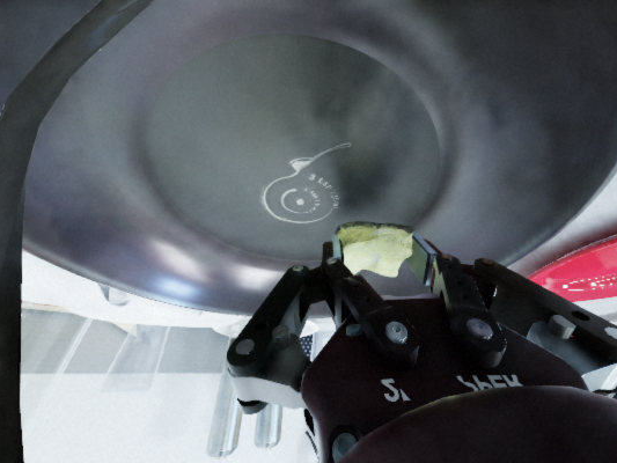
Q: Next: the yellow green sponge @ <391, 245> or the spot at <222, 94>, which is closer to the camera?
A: the spot at <222, 94>
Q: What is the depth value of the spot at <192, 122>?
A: Close to 130 mm.
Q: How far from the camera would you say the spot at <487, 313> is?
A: Somewhere near 67 mm.
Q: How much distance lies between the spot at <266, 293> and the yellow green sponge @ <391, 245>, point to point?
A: Roughly 178 mm.
